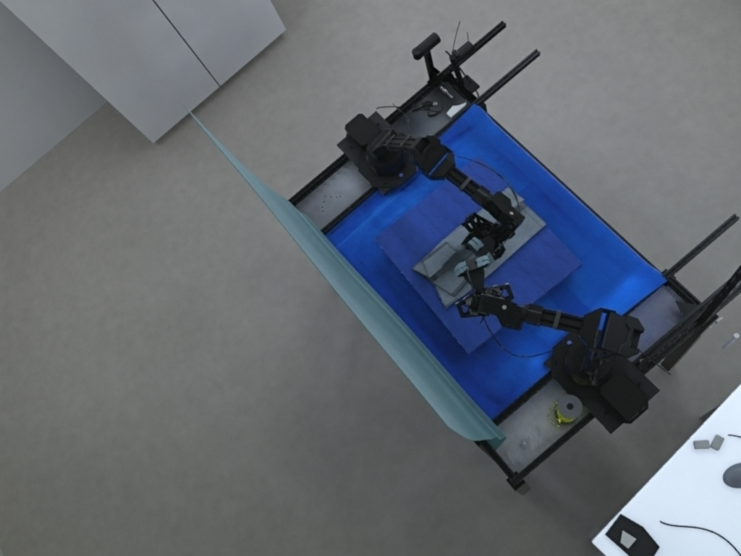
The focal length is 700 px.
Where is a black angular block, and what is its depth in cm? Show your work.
Pixel: (638, 546)
Edges: (623, 550), (644, 527)
Apparent span = √((644 - 623)² + (550 - 527)²) = 31 px
True span ≈ 8.6 cm
Depth = focal length · true span / apparent span = 700 · 8.6 / 31 = 194.2 cm
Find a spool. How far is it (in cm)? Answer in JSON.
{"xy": [572, 411], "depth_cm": 194.1}
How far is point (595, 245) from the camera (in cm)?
215.6
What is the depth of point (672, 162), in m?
2.932
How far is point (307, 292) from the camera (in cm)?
314.3
